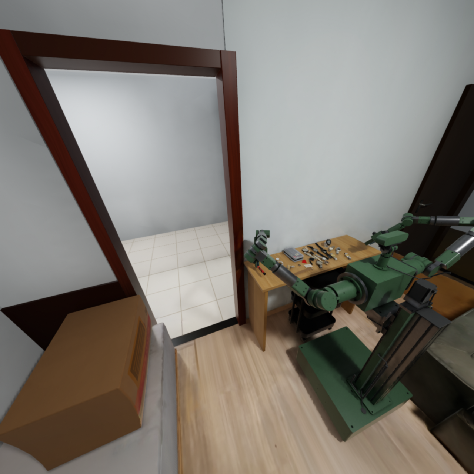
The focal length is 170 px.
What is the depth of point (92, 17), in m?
0.657
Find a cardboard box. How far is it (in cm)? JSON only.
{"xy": [47, 424], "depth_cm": 69.1}
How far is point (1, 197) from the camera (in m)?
0.791
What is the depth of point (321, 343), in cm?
140.9
